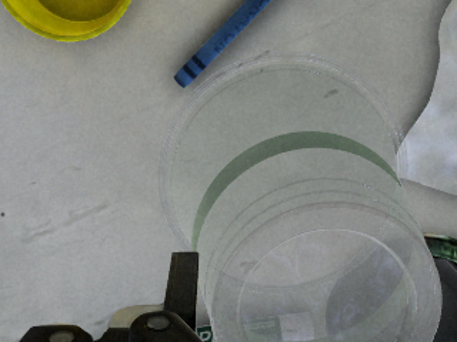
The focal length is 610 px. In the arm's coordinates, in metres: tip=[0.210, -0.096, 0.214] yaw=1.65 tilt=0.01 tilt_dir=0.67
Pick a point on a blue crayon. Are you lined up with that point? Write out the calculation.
Blue crayon: pixel (216, 40)
Where the gripper would land: (263, 154)
Offset right in the image ≈ -0.025 m
Offset up in the image ≈ 0.053 m
Image right, in the arm's axes = (cos(yaw), sin(yaw)) = (cos(1.65), sin(1.65)) = (-0.079, 0.997)
Image up, in the arm's axes = (-sin(yaw), cos(yaw)) = (-0.997, -0.079)
Move = offset right × image right + offset up × image up = -0.025 × (-0.079, 0.997) + 0.053 × (-0.997, -0.079) = (-0.051, -0.029) m
Goal = tip + move = (0.210, -0.096) + (-0.051, -0.029) = (0.159, -0.125) m
Length of the move = √((-0.051)² + (-0.029)²) = 0.059 m
Lined up (within 0.02 m)? 0.059 ≥ 0.02, so no
